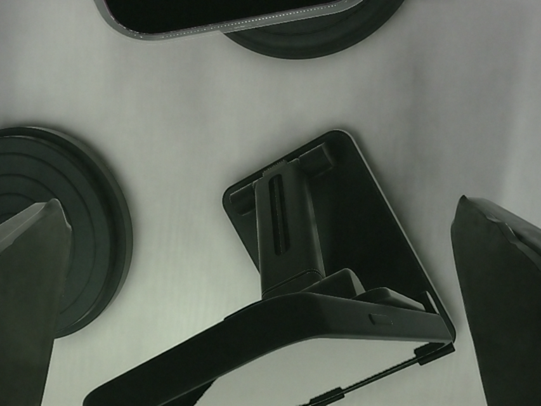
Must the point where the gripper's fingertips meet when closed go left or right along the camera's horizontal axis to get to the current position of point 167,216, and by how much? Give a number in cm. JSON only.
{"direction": "left", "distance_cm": 5.0}

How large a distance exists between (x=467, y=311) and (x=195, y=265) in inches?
8.79

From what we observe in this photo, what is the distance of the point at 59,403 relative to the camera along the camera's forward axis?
383 mm

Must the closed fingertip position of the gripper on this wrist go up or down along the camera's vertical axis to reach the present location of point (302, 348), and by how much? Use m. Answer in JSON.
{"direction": "down", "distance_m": 0.039}

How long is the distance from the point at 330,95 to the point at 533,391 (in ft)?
0.750

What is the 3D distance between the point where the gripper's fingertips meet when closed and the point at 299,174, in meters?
0.156

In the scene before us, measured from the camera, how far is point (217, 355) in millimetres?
165

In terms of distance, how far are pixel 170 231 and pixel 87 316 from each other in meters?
0.063

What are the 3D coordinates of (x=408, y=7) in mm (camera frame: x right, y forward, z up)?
(62, 313, 87)

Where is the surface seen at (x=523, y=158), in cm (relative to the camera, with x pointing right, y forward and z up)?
(11.2, 31.1, 2.0)

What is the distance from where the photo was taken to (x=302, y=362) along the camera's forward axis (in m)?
0.197

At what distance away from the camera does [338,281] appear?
23.2 cm

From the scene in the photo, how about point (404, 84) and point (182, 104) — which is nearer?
point (404, 84)

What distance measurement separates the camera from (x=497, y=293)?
0.127 metres

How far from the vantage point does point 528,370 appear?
0.114 meters

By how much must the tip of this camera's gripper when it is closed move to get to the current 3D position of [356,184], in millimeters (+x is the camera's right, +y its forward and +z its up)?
(42, 175, 6)

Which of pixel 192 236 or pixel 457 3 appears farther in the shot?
pixel 192 236

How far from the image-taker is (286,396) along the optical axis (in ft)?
0.831

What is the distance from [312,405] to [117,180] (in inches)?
5.84

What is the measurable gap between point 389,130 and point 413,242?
0.054 metres

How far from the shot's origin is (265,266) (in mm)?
262

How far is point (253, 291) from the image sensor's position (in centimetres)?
34.8

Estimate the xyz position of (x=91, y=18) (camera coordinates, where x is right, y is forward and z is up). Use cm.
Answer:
(-9.0, 34.6, 9.3)

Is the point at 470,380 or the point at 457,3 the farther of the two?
the point at 470,380
